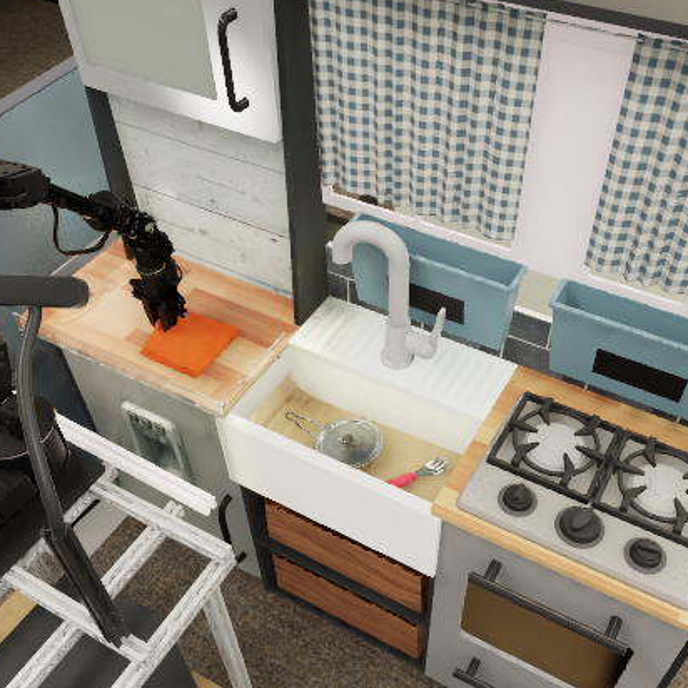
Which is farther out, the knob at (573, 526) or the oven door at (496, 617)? Probably the oven door.
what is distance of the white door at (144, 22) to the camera Estimated at 99.0 cm.
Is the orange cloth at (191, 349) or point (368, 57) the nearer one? Closer: point (368, 57)
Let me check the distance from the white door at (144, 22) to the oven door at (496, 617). Around 89.1 cm.
